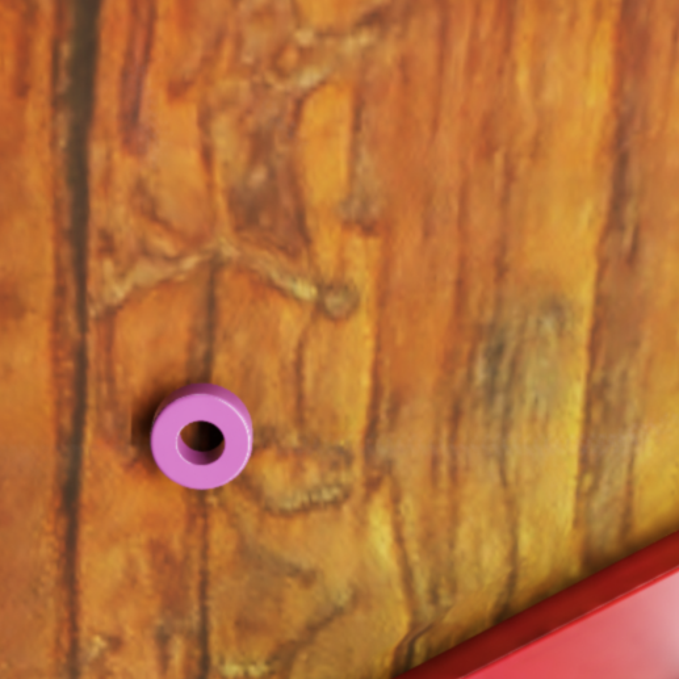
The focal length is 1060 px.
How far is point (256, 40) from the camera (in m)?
0.194
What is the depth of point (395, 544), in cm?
22.5
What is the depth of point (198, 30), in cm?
19.3
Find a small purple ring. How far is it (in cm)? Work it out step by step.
Pixel: (214, 472)
Edge pixels: (200, 383), (200, 489)
Apparent span = 489 − 383 = 106 px
Physical span ≈ 2.1 cm
Depth = focal length × physical span ÷ apparent span = 1060 × 2.1 ÷ 106 = 21.0 cm
